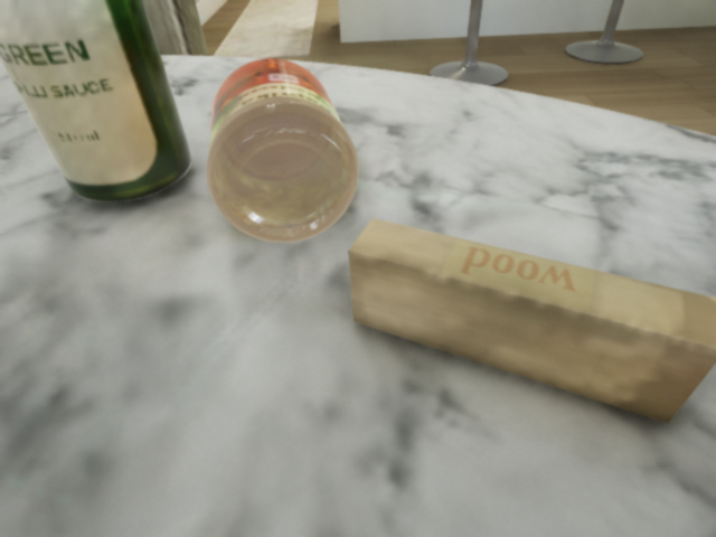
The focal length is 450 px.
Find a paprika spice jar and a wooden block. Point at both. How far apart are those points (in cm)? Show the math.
Paprika spice jar: at (261, 144), depth ≈ 12.3 cm
Wooden block: at (619, 324), depth ≈ 8.7 cm
Offset across the image ≈ 8.8 cm
Depth offset = 12.3 - 8.7 = 3.6 cm
Straight-line distance = √(offset across the image² + depth offset²) = √(8.8² + 3.6²) = 9.5 cm
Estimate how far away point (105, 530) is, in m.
0.087
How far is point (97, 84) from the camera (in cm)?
14.5
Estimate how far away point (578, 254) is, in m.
0.141
